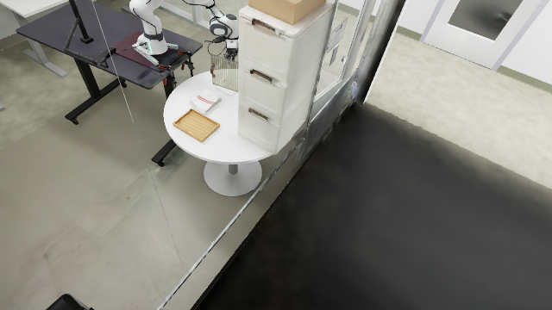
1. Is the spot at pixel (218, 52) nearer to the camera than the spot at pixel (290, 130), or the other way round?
The spot at pixel (290, 130)
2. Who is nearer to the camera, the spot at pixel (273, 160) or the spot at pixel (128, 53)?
The spot at pixel (128, 53)
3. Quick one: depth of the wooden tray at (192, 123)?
Approx. 2.09 m
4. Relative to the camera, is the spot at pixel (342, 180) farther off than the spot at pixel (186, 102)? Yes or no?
Yes
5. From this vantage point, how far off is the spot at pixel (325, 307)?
Approx. 2.18 m
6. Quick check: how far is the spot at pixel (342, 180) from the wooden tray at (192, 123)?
Approx. 1.43 m
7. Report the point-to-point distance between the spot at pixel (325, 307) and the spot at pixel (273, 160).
Approx. 1.28 m
